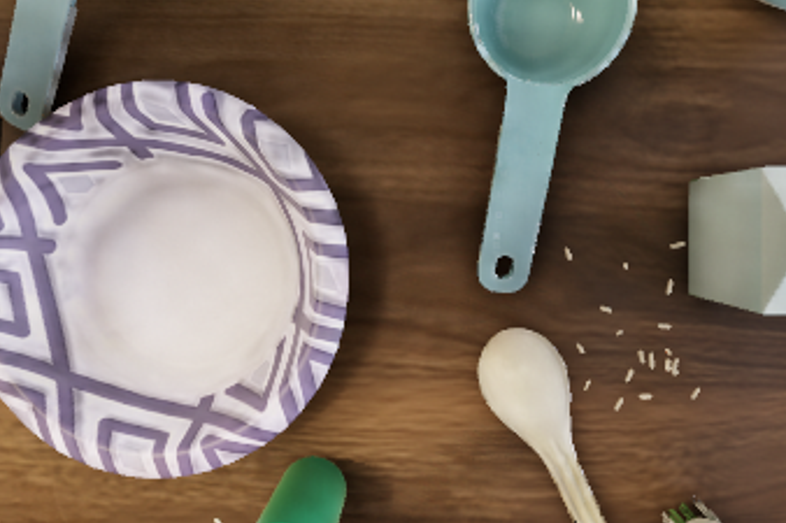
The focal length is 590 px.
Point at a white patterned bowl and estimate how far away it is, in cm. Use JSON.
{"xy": [205, 270], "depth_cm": 25.9}
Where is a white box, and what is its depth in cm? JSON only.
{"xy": [742, 249], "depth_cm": 21.1}
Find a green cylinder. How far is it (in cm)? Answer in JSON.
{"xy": [298, 517], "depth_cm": 20.6}
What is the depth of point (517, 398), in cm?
24.7
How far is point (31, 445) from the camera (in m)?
0.264
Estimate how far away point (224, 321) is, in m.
0.259
